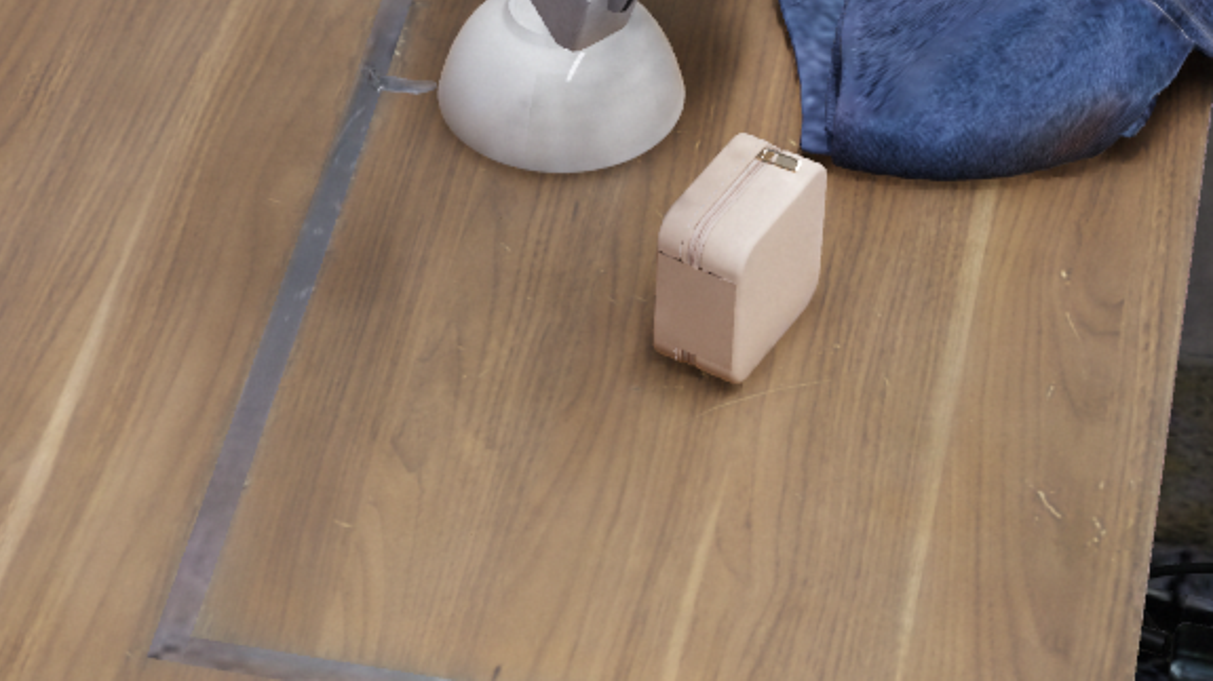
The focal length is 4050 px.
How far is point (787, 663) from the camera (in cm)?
196.6
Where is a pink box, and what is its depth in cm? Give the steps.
Location: (771, 216)
Edge pixels: (693, 364), (783, 152)
Size in the image = sqrt((783 - 693)**2 + (364 - 152)**2) = 230 px
Real size ~ 12.1 cm
Depth = focal length * real size / size in the image = 4050 * 12.1 / 230 = 213.1 cm
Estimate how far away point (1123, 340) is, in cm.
213.4
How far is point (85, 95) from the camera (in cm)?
231.1
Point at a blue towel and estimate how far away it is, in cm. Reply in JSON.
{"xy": [927, 76], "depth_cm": 223.3}
